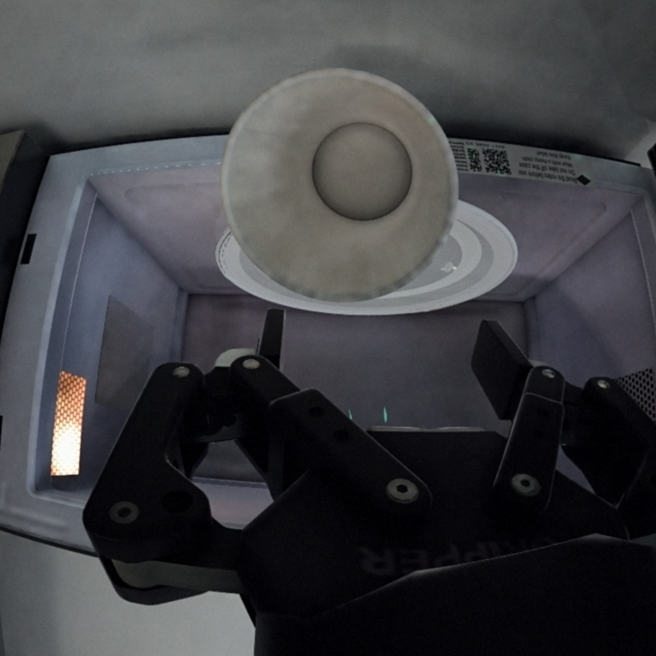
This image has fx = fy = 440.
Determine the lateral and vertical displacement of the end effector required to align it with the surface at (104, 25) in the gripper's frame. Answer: left 15.0cm and up 14.9cm
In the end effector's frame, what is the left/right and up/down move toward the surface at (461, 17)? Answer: right 5.9cm and up 14.5cm
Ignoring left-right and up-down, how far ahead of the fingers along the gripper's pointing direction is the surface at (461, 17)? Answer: 9.8cm
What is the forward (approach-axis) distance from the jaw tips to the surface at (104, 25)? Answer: 10.9cm
